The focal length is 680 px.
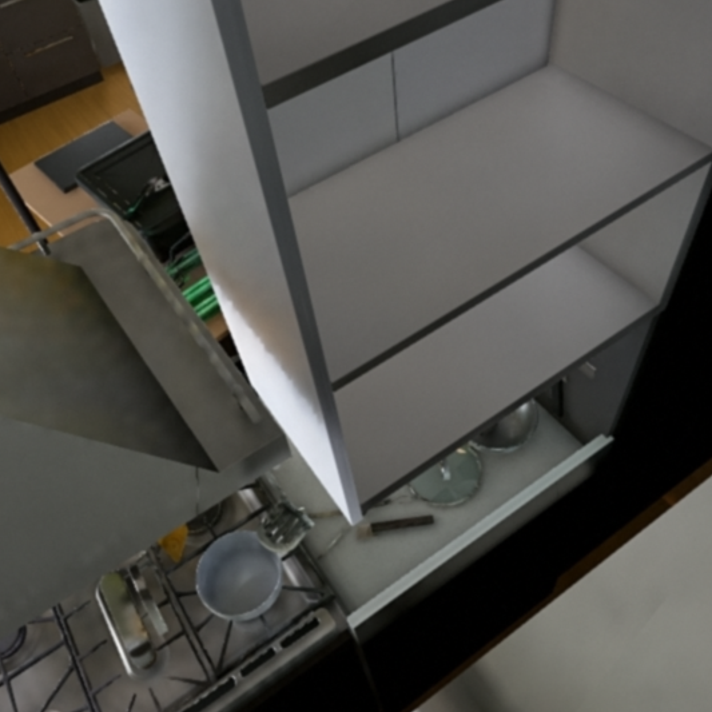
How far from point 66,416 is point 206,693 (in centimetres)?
92.9

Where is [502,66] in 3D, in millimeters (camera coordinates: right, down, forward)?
(214, -423, 992)

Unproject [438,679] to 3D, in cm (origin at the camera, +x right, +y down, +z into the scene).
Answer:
(25.5, 99.7, 209.5)

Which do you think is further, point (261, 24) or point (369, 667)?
point (369, 667)

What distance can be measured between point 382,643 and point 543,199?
41.07 inches

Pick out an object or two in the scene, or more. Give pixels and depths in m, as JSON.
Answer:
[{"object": "brown handled utensil", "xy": [368, 529], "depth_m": 1.498}, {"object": "gray bowl", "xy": [250, 576], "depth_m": 1.415}]

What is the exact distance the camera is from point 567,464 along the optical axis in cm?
144.5

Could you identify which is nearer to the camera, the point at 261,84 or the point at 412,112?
the point at 261,84

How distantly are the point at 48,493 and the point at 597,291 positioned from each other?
0.900 metres

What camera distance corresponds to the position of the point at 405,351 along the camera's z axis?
1104mm

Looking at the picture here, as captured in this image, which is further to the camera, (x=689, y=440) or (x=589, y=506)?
(x=689, y=440)

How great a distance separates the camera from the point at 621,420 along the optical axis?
151.4 centimetres

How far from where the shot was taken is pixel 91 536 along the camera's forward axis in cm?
64.5

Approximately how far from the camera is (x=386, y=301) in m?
0.776

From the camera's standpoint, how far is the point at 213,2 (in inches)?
15.49

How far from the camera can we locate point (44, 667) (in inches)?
56.09

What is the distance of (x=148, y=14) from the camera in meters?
0.521

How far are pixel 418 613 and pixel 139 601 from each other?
0.614 meters
